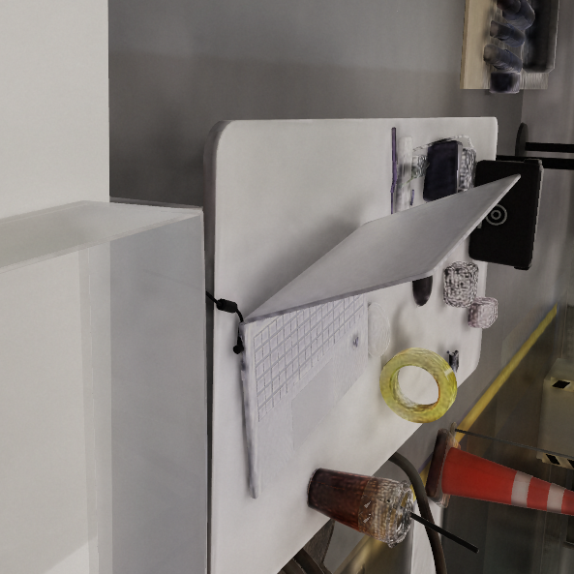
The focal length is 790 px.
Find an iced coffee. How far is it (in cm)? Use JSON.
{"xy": [353, 508], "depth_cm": 105.4}
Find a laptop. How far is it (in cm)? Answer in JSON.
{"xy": [308, 347], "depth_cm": 102.0}
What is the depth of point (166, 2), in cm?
184.0
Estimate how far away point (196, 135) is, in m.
2.010
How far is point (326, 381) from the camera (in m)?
1.085
